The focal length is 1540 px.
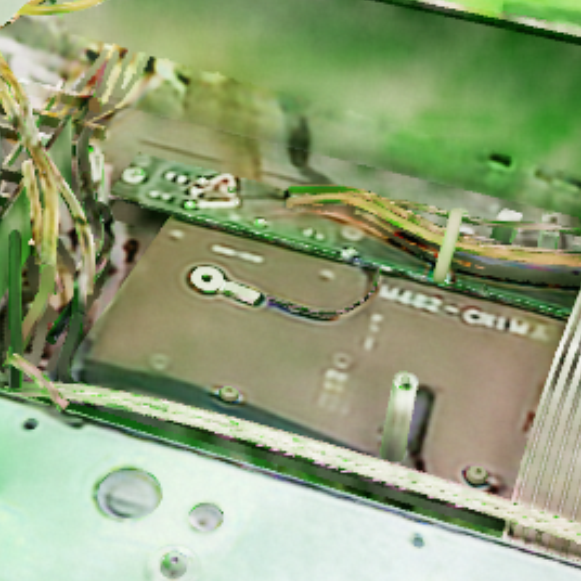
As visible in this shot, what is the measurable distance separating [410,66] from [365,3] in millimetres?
21

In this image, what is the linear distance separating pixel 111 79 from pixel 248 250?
86 mm

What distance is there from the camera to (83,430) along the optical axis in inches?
13.03

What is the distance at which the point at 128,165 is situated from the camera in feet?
1.328

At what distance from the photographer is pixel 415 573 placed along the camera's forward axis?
1.026 feet

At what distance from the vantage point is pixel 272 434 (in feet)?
1.081

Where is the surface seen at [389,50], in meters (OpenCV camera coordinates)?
(0.027, -0.064, 0.414)

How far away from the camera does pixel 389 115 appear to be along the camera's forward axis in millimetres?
422

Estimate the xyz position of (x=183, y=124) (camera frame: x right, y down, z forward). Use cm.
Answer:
(-3.1, -4.7, 43.7)

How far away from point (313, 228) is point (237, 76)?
6.1cm

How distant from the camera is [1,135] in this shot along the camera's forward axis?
429mm

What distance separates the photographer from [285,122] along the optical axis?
0.431 meters

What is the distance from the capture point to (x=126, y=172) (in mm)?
403

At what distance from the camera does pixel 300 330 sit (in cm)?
36.7

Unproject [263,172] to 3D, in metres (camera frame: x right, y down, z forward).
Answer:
(-0.007, -0.033, 0.425)
